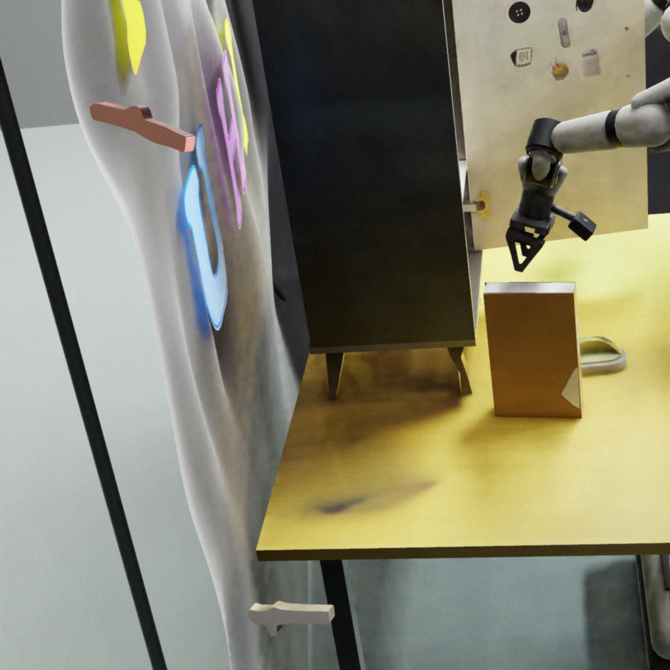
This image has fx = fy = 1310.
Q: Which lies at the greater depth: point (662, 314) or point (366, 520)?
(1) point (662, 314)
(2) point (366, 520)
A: (1)
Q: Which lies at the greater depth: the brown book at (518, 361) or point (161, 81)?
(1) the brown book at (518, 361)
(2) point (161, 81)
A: (1)
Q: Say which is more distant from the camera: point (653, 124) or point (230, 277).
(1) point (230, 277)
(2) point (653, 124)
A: (1)
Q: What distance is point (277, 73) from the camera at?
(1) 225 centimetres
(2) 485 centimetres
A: (1)
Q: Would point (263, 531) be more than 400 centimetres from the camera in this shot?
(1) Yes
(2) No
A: (2)
